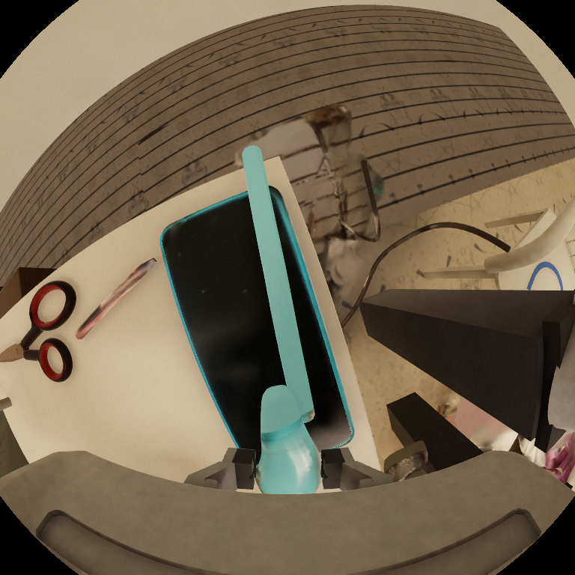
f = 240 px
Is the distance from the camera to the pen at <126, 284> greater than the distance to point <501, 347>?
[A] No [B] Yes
A
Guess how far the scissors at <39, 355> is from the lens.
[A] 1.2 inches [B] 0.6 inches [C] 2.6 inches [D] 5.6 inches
D
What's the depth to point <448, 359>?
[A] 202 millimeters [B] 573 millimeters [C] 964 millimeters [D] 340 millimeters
D
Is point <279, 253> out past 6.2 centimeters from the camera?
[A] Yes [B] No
A
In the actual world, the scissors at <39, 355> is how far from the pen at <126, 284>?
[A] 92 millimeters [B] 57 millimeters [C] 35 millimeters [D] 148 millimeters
D
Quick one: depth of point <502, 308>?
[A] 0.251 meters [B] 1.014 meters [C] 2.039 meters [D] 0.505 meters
A
